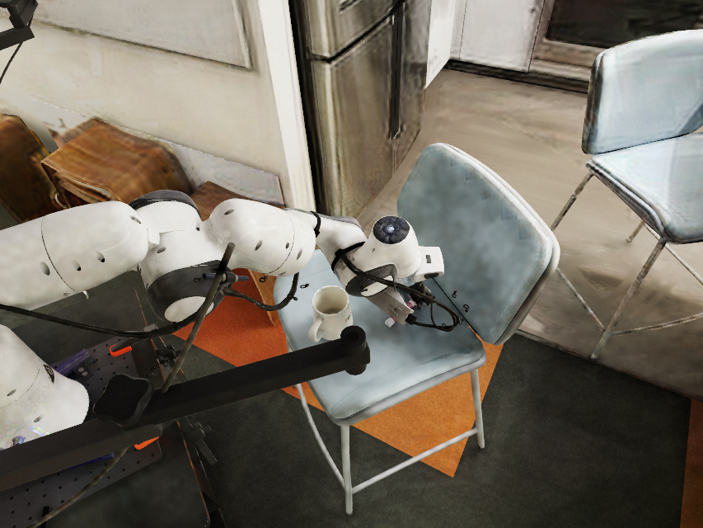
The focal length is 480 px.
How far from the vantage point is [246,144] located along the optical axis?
171.3cm

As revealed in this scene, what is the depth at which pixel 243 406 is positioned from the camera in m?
1.714

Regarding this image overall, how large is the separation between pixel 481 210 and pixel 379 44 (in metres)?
1.008

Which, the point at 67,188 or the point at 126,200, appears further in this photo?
the point at 67,188

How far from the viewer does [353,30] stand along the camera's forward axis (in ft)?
5.296

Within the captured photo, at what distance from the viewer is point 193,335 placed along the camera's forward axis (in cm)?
29.2

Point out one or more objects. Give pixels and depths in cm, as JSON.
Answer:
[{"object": "white mug", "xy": [333, 315], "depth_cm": 109.8}, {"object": "blue chair", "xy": [673, 199], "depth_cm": 144.4}, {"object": "wooden stool", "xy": [111, 156], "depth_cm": 190.1}]

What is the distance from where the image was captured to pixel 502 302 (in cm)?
104.6

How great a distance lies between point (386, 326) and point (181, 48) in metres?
1.108

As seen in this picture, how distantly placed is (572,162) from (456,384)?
4.783 ft

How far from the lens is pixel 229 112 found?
164.2cm

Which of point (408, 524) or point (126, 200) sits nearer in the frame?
point (408, 524)

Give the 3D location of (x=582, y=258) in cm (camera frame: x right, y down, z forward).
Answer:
(98.2, -2.3, 210.0)

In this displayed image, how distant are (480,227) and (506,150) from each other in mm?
1696

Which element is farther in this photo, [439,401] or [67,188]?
[67,188]

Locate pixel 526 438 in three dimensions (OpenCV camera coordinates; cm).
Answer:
(57.0, 57.1, 160.3)

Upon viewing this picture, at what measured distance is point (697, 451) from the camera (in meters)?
1.557

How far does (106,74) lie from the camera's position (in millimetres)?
1874
